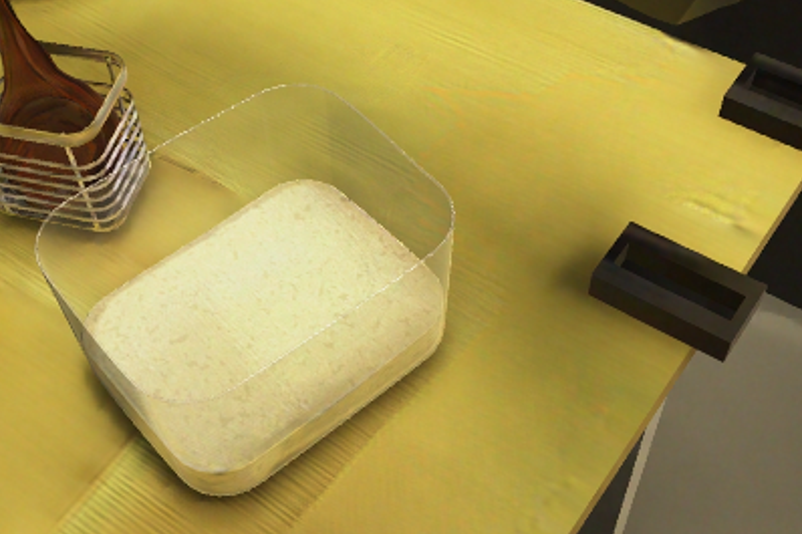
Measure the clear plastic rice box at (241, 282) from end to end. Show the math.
True size ≈ 20.9 cm
Edge pixels: (105, 385), (409, 157)
Size in pixels = √((409 − 105)² + (385 − 157)²) = 380 px
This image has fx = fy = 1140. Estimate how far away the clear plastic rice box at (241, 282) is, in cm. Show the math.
Distance = focal length × true size / size in pixels = 1140 × 20.9 / 380 = 62.7 cm
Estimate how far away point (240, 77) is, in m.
0.837
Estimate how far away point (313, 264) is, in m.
0.689
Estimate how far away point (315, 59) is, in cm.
84.4
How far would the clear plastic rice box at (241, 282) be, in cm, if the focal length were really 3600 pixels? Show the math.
Distance = focal length × true size / size in pixels = 3600 × 20.9 / 380 = 198.0 cm
